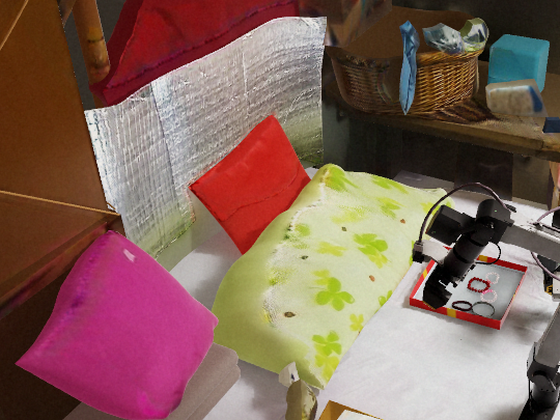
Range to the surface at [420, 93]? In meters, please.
2.55 m

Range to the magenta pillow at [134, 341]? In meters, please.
1.70 m

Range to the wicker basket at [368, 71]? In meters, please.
2.53 m

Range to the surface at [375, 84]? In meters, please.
2.56 m

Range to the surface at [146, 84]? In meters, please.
2.20 m

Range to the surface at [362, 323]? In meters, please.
2.08 m

